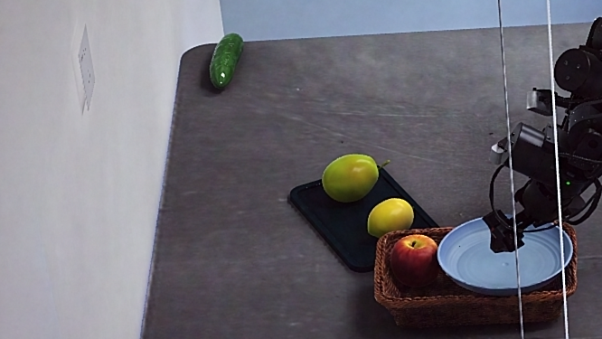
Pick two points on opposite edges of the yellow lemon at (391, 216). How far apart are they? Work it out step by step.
True span ≈ 7.3 cm
Edge pixels: (368, 223), (413, 210)
Span in pixels = √((413 − 368)² + (223 − 210)²) = 47 px
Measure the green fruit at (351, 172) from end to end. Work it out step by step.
True span ≈ 8.3 cm
Edge pixels: (334, 199), (364, 155)
Span in pixels = √((364 − 334)² + (199 − 155)²) = 53 px
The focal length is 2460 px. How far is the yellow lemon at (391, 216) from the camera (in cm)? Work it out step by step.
Distance = focal length × true span ÷ span in pixels = 2460 × 7.3 ÷ 47 = 382.1 cm
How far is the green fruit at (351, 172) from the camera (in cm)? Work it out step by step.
Distance = focal length × true span ÷ span in pixels = 2460 × 8.3 ÷ 53 = 385.2 cm
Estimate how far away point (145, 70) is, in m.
3.830
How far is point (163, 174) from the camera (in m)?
3.952
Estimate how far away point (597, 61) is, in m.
3.548
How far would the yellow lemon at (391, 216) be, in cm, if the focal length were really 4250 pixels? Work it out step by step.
Distance = focal length × true span ÷ span in pixels = 4250 × 7.3 ÷ 47 = 660.1 cm
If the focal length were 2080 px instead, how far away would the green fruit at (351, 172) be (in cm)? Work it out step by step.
Distance = focal length × true span ÷ span in pixels = 2080 × 8.3 ÷ 53 = 325.7 cm
